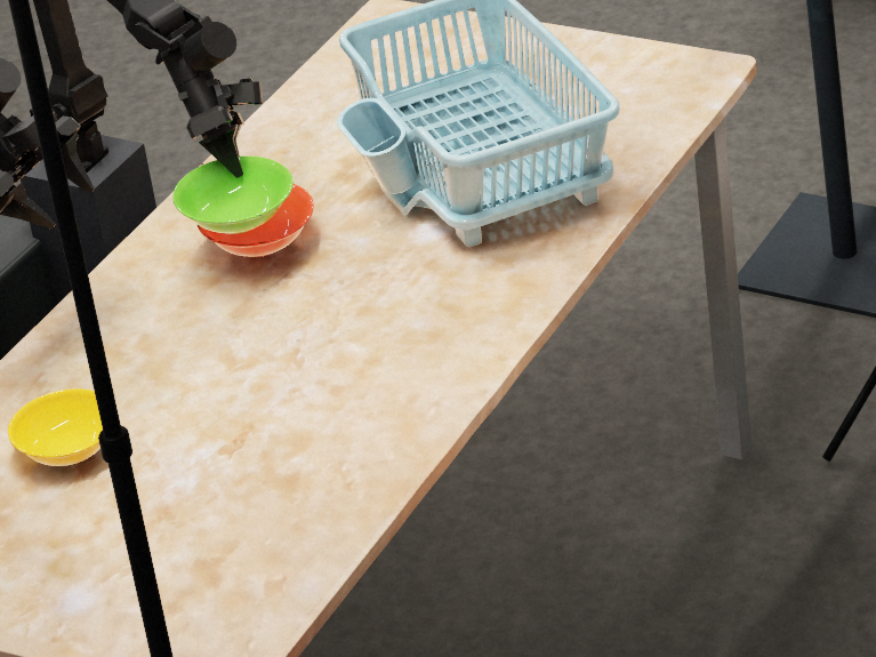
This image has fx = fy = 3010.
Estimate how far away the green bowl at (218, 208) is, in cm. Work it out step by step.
Actual size ≈ 16.9 cm
Opposite edges: (173, 204), (292, 187)
Apparent size = √((292 − 173)² + (204 − 187)²) = 120 px
Distance from the camera = focal length × actual size / apparent size = 3010 × 16.9 / 120 = 423.9 cm
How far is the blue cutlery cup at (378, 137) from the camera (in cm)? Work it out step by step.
Actual size ≈ 15.6 cm
Opposite edges: (354, 102), (412, 185)
Apparent size = √((412 − 354)² + (185 − 102)²) = 101 px
Distance from the camera = focal length × actual size / apparent size = 3010 × 15.6 / 101 = 464.9 cm
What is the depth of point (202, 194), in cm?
435.7
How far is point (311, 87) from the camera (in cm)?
479.9
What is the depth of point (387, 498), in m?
3.882
